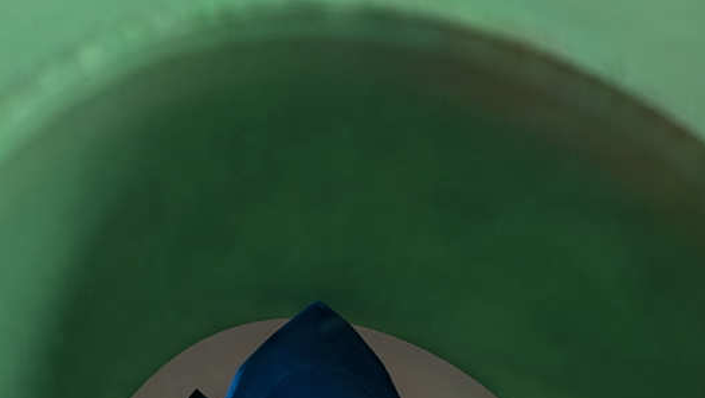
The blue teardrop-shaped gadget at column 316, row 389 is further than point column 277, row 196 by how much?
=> roughly 36 mm
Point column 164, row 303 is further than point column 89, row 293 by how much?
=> roughly 34 mm
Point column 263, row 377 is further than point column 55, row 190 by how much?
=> roughly 79 mm
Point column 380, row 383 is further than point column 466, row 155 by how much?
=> roughly 64 mm
